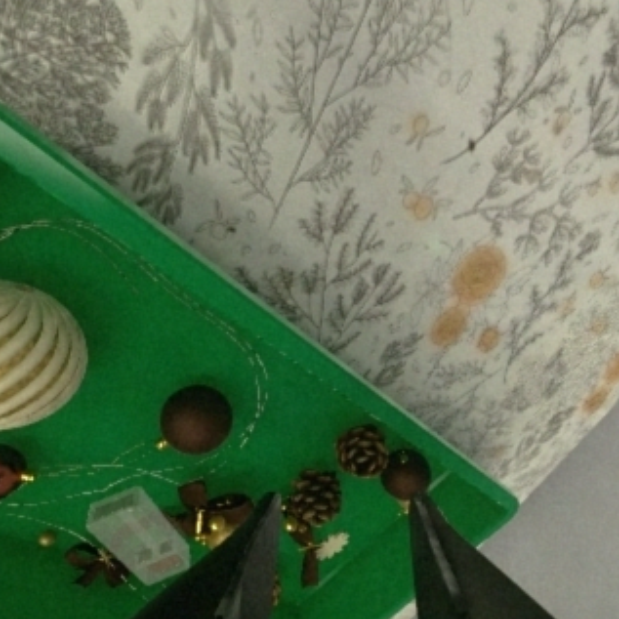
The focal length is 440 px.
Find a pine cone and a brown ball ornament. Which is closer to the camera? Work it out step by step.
Pine cone: pixel (366, 442), depth ≈ 29.7 cm
Brown ball ornament: pixel (188, 426), depth ≈ 23.1 cm
Depths: 23.1 < 29.7
Answer: brown ball ornament
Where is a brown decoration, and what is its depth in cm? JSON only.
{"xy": [307, 510], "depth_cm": 30.3}
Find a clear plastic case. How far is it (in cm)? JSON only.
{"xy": [114, 514], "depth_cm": 26.8}
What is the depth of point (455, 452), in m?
0.29
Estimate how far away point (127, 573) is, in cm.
30.9
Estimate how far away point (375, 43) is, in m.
0.20
